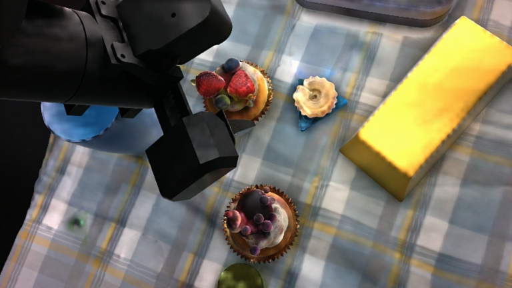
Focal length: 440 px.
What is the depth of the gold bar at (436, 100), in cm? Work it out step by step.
True span ≈ 15.8 cm
Edges: (370, 176), (494, 35)
Span in the image = √((494 - 370)² + (176 - 35)²) = 188 px
Depth = focal length × true span / span in the image = 440 × 15.8 / 188 = 37.0 cm
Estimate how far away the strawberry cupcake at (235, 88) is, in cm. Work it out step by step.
True span ≈ 7.6 cm
Edges: (190, 80), (271, 96)
Span in the image = √((271 - 190)² + (96 - 80)²) = 83 px
Depth = focal length × true span / span in the image = 440 × 7.6 / 83 = 40.3 cm
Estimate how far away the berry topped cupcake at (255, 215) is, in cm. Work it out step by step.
True span ≈ 6.8 cm
Edges: (239, 191), (282, 256)
Span in the image = √((282 - 239)² + (256 - 191)²) = 78 px
Depth = focal length × true span / span in the image = 440 × 6.8 / 78 = 38.4 cm
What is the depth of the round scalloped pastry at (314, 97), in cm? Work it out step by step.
True span ≈ 4.0 cm
Edges: (301, 111), (330, 82)
Span in the image = √((330 - 301)² + (111 - 82)²) = 41 px
Depth = focal length × true span / span in the image = 440 × 4.0 / 41 = 42.9 cm
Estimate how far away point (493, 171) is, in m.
0.39
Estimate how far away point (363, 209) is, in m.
0.40
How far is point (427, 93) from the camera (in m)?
0.37
